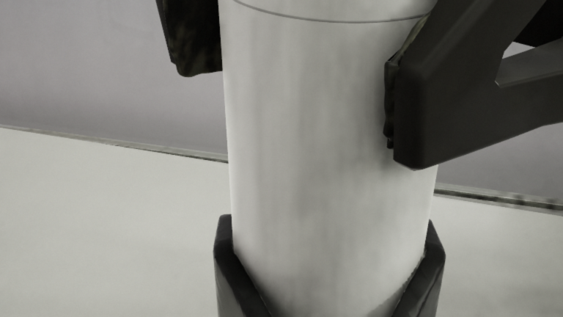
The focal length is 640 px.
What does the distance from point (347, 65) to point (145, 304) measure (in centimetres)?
43.6

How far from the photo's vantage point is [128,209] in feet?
1.89

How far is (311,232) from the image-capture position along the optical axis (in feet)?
0.30

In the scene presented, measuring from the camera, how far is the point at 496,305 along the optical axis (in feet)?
1.58

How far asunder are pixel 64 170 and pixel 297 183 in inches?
22.72

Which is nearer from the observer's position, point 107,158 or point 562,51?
point 562,51

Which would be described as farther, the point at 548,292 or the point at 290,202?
the point at 548,292

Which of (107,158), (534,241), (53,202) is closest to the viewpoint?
(534,241)

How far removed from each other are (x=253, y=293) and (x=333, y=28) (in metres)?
0.05

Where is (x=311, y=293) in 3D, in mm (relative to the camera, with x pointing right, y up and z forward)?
(5, -21, 99)

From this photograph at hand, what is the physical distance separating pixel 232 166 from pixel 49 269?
459 mm

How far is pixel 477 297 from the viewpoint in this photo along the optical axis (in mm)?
487

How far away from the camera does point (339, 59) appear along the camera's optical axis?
0.08 m

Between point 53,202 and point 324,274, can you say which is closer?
point 324,274

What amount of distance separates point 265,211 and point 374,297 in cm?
2.3

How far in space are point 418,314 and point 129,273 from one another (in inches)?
17.26

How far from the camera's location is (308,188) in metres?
0.09

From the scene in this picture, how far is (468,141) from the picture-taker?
0.268 ft

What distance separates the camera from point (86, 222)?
560mm

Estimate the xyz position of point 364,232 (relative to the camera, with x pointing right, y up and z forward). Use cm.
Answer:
(1.2, -1.1, 9.3)

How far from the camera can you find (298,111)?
0.08 metres

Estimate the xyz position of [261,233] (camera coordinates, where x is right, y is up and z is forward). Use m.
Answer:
(-0.003, -0.011, 0.098)

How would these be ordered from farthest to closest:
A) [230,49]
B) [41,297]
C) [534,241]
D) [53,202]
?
1. [53,202]
2. [534,241]
3. [41,297]
4. [230,49]
